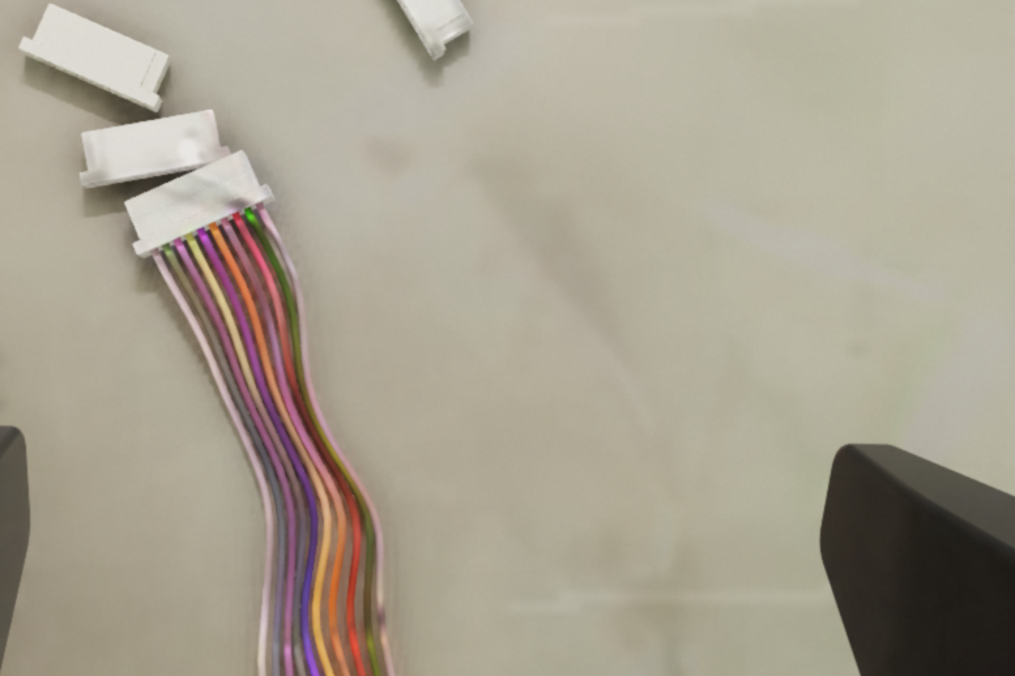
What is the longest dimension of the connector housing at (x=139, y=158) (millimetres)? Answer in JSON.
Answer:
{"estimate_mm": 21}
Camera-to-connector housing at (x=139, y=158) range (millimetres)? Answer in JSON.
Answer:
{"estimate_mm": 214}
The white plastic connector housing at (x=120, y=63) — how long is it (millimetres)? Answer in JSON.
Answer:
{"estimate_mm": 21}
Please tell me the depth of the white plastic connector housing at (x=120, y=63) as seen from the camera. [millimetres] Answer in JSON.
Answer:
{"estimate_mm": 215}
